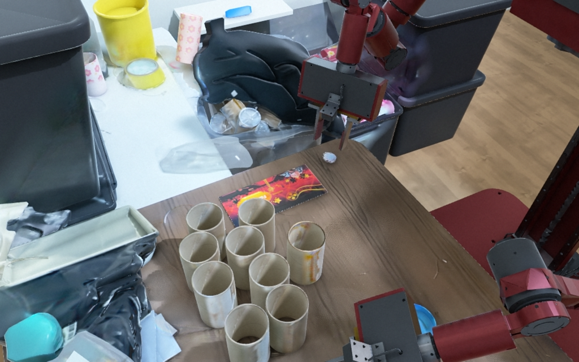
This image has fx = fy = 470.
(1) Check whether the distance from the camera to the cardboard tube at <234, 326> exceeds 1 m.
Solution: Nope
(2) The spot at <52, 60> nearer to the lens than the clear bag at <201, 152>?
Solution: Yep
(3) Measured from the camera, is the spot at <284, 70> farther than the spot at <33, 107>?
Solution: Yep
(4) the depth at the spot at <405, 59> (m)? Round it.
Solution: 1.73 m
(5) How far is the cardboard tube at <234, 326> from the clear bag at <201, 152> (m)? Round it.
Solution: 0.48 m
